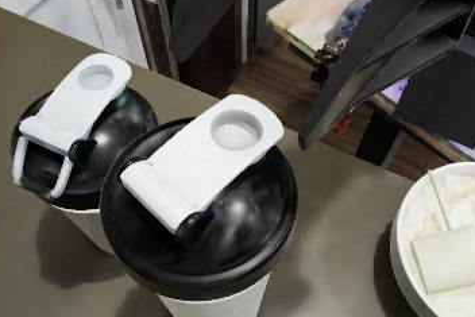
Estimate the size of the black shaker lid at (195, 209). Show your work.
True size: about 9.2 cm
Opposite edges: (110, 246), (291, 169)
Apparent size = sqrt((291 - 110)^2 + (246 - 169)^2) = 197 px
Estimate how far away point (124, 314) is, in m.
0.373
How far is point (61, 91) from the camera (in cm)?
27.6
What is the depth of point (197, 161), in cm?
19.3
